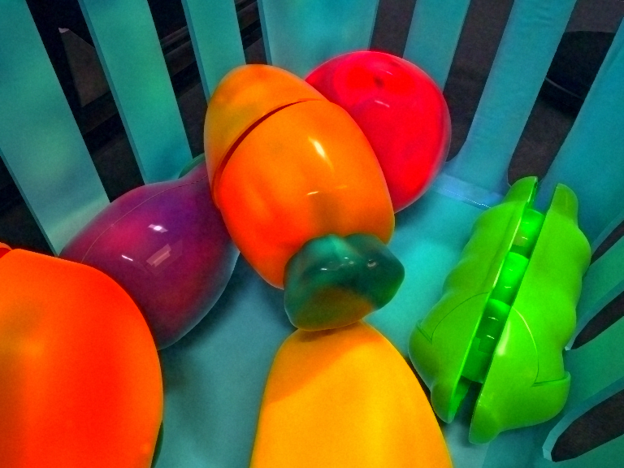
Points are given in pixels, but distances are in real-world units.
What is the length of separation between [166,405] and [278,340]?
32mm

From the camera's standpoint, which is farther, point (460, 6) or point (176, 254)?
point (460, 6)

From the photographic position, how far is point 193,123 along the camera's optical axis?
215mm

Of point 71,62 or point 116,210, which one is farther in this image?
point 71,62

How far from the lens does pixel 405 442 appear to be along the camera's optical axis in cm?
7.3

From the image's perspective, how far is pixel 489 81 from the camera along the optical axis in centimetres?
16.4

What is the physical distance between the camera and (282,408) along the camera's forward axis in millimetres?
86

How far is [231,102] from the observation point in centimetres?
10.9

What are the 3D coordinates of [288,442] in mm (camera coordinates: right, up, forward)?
(-4, -34, 79)

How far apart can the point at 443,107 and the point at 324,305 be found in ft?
0.296

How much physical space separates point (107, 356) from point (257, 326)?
6.5 cm

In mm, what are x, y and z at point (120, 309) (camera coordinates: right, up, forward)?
(-31, -12, 77)

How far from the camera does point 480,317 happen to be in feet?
0.346

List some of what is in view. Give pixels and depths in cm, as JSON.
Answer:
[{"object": "orange carrot", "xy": [317, 218], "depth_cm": 8.7}, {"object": "green vegetable", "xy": [530, 347], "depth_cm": 10.0}]

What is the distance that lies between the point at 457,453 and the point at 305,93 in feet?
0.286

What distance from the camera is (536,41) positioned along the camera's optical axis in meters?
0.152

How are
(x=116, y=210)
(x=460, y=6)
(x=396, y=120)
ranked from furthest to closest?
(x=460, y=6)
(x=396, y=120)
(x=116, y=210)

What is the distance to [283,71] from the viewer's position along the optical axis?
4.68 inches
